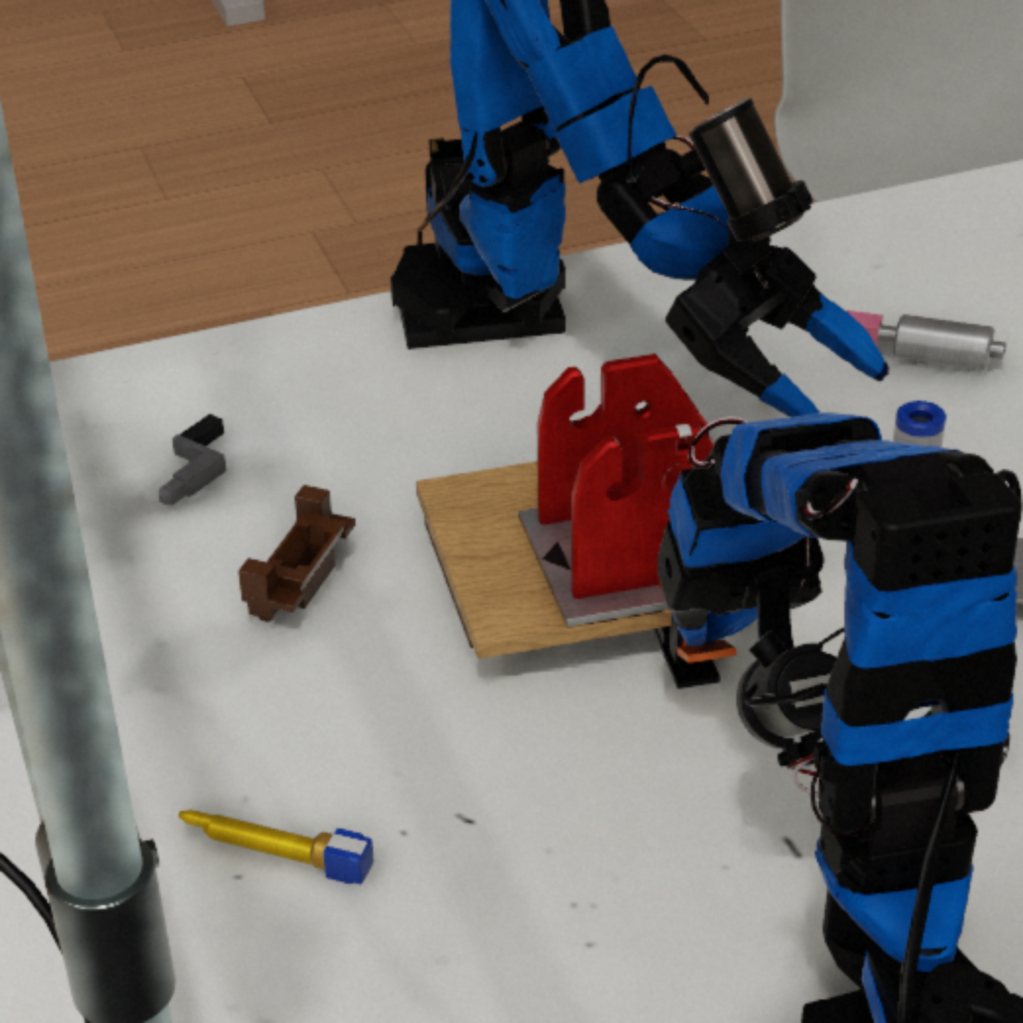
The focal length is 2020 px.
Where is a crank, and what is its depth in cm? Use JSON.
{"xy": [189, 440], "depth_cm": 117.7}
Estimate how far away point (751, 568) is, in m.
0.89
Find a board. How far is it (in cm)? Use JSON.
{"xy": [487, 556], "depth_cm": 104.4}
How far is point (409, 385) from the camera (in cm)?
123.0
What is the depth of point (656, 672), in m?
1.01
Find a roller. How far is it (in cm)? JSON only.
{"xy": [980, 342], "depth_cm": 118.7}
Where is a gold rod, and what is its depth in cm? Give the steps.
Position in the image: (334, 857)
Edge pixels: (178, 814), (372, 863)
Size in pixels = √((372 - 178)² + (863 - 814)²) = 200 px
Physical size ≈ 9.6 cm
Depth = focal length · physical size / size in pixels = 2020 · 9.6 / 200 = 97.0 cm
